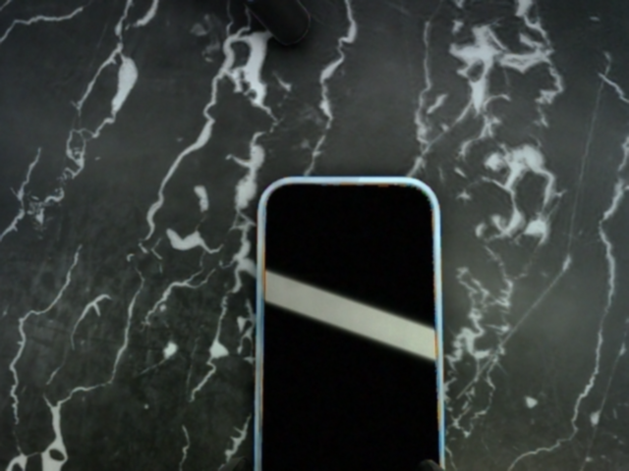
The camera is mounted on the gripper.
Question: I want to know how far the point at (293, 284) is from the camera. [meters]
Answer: The depth is 0.199 meters.

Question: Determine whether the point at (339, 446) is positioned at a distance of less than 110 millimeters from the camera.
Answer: No.

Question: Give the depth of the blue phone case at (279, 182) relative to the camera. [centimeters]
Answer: Maybe 20.5 centimeters.

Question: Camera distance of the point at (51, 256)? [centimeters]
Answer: Estimated at 22.0 centimeters.

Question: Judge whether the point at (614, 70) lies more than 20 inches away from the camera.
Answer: No.

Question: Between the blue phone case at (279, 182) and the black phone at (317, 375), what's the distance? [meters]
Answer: It comes to 0.080 meters.

